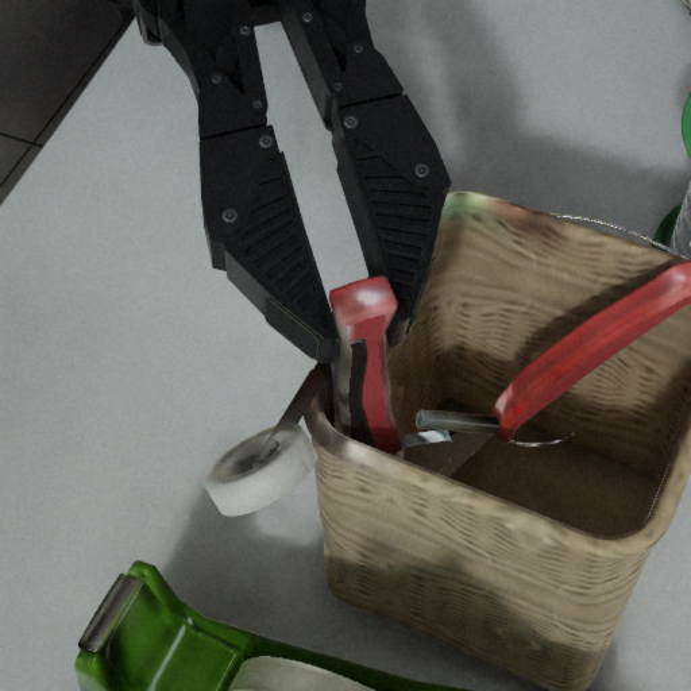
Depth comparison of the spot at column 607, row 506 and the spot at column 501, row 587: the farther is the spot at column 607, row 506.
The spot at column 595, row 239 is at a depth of 46.0 cm.
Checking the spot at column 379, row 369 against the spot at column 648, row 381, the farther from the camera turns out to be the spot at column 648, row 381.
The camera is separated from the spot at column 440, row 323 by 54.2 cm.
